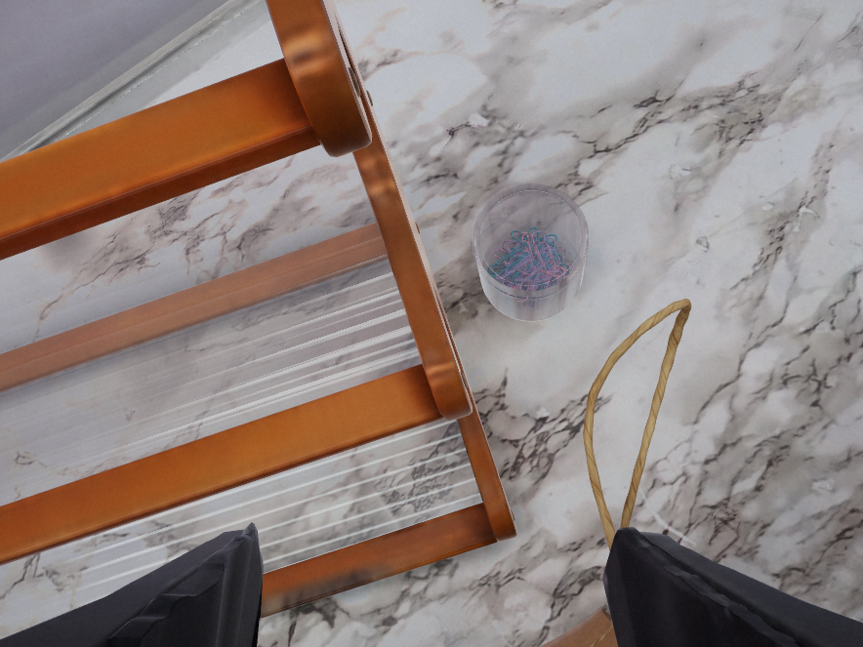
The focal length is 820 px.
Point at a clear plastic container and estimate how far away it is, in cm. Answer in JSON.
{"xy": [516, 252], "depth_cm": 41.5}
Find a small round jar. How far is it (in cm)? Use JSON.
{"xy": [543, 309], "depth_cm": 44.3}
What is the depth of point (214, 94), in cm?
18.5
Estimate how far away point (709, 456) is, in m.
0.436
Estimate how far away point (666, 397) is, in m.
0.446
